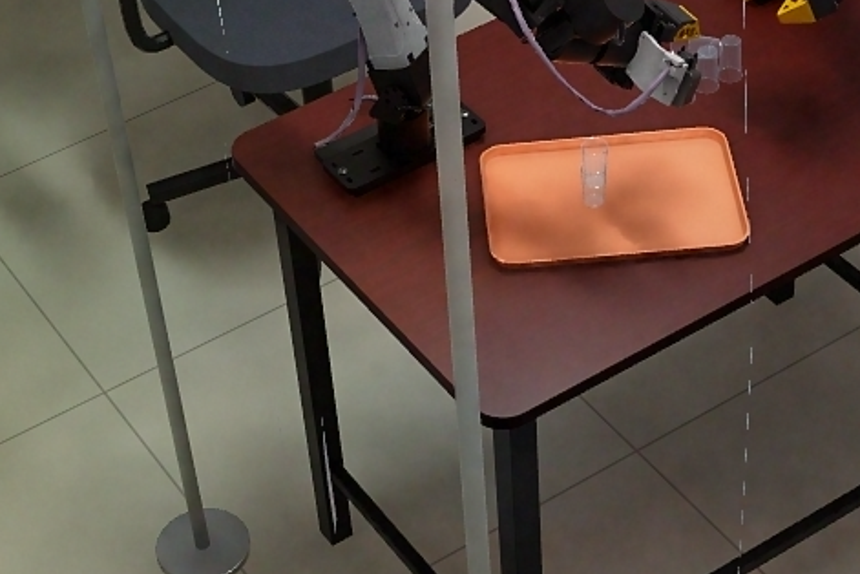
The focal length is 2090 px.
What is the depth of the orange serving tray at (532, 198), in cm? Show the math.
Real size ≈ 29.7 cm
Edge pixels: (485, 209), (739, 186)
Apparent size = √((739 − 485)² + (209 − 186)²) = 255 px
Depth = focal length × real size / apparent size = 2090 × 29.7 / 255 = 243.4 cm
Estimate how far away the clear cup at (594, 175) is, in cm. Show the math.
Real size ≈ 5.9 cm
Edge pixels: (594, 157), (594, 208)
Apparent size = 208 − 157 = 51 px
Depth = focal length × real size / apparent size = 2090 × 5.9 / 51 = 241.8 cm
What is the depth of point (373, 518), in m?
2.87
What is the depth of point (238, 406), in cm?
328.4
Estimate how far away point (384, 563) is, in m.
3.03
